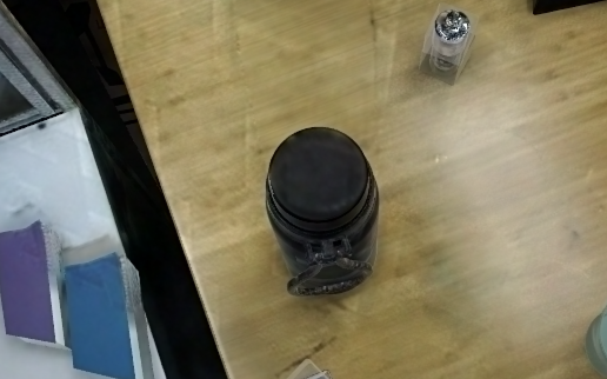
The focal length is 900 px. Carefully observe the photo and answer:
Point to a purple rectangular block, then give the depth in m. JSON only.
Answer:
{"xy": [41, 285], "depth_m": 0.828}

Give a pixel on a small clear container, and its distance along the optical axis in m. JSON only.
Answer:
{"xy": [440, 62], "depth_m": 0.821}

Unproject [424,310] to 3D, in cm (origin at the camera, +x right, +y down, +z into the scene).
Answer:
(10.6, 10.6, 79.8)

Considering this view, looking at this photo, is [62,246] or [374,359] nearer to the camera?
[374,359]

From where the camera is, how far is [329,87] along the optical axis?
0.862 m

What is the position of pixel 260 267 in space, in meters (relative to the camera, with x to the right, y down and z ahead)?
(-0.039, 0.071, 0.817)

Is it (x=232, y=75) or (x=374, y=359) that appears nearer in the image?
(x=374, y=359)

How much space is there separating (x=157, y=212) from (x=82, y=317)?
0.485 m

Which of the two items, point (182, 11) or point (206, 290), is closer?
point (206, 290)

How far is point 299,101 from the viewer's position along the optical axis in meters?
0.860

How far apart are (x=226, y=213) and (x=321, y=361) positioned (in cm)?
16.1

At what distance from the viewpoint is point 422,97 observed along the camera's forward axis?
854 mm

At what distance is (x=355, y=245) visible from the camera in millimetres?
649

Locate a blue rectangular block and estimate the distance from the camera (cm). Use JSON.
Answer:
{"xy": [119, 354], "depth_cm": 80.6}

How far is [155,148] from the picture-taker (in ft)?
2.804

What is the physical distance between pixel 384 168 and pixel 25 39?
0.336m

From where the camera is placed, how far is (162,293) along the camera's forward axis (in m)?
1.051

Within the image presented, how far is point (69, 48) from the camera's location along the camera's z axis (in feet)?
5.799

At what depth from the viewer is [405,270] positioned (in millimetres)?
808

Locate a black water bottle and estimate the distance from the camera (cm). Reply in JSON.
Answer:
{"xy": [331, 272], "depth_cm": 70.9}

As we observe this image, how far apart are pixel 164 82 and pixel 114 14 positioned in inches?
3.60
